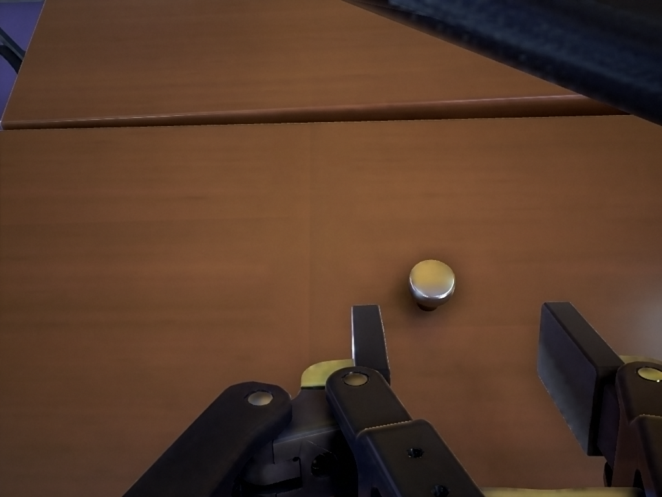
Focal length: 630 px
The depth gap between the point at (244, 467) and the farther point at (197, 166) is 0.14 m.
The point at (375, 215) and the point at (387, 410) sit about 0.13 m from each other.
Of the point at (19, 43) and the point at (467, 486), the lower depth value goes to the point at (467, 486).
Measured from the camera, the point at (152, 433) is 0.20 m away.
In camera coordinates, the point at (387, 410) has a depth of 0.11 m.
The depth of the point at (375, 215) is 0.24 m.
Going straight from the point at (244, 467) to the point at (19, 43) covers 1.02 m.
